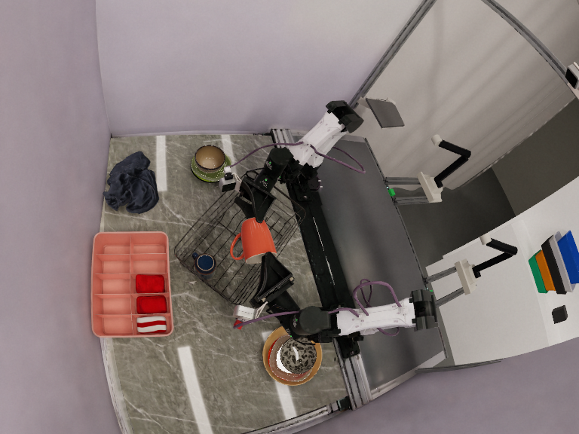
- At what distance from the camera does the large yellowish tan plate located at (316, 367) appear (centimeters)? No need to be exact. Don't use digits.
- Eighty-one centimetres
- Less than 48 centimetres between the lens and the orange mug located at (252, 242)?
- No
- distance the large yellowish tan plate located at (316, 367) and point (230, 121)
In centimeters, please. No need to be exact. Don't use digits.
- One hundred two centimetres
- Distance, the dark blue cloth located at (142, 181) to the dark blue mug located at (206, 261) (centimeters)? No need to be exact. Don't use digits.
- Thirty-seven centimetres
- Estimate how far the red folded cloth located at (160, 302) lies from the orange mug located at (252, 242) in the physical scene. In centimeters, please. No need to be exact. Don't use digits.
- Thirty-two centimetres
